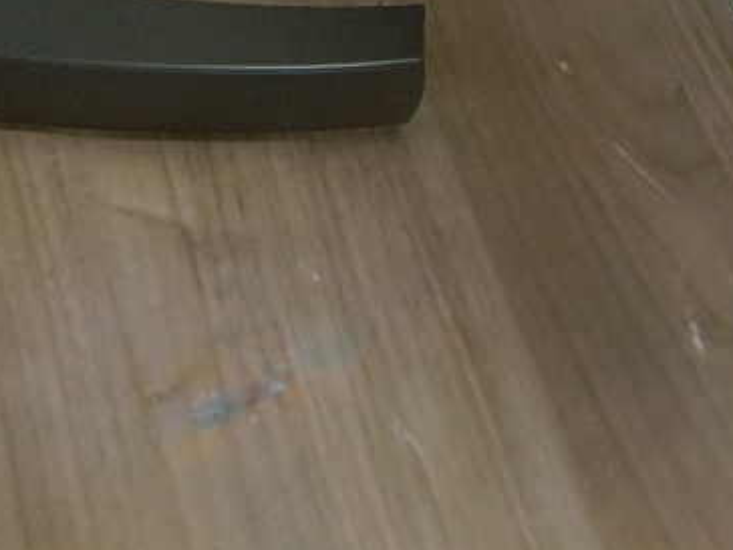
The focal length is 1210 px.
Say the depth of the spot at [329, 510].
[a] 29.4 cm [b] 47.7 cm
=> a
Say the depth of the spot at [313, 329].
[a] 31.6 cm [b] 58.3 cm
=> a
Say the depth of the spot at [230, 7].
[a] 20.0 cm [b] 31.9 cm
=> b
Say the depth of the spot at [611, 140].
[a] 74.7 cm [b] 35.7 cm
=> b
Say the depth of the spot at [431, 526].
[a] 48.4 cm [b] 29.6 cm
=> b
Say the depth of the spot at [605, 375].
[a] 57.0 cm [b] 32.1 cm
=> b
Work out how far the spot at [168, 440] is from the camera's viewpoint.
[a] 29.7 cm [b] 18.8 cm [c] 47.1 cm [d] 74.6 cm
=> a
